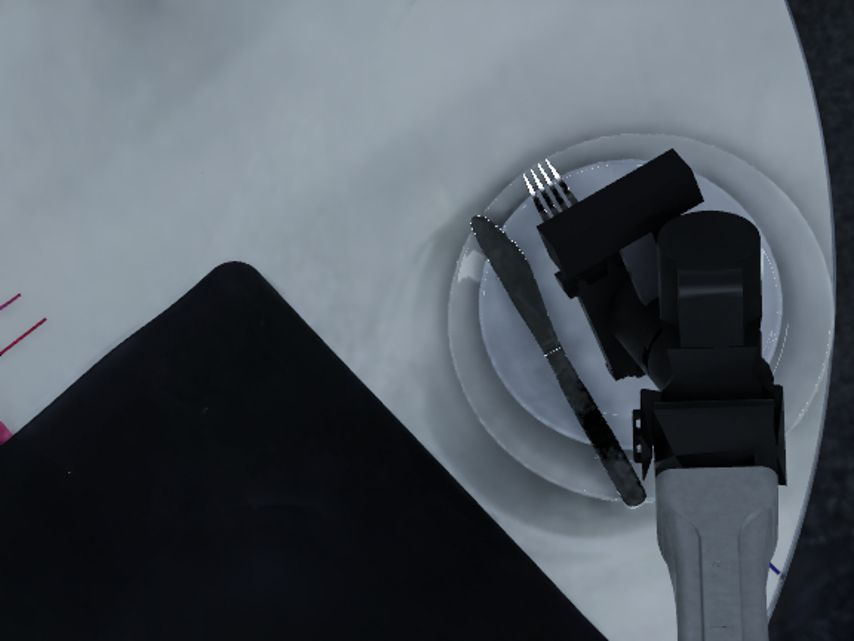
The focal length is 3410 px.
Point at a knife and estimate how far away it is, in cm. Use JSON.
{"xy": [540, 322], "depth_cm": 211.6}
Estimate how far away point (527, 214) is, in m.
2.142
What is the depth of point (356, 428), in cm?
213.4
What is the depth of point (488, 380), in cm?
212.4
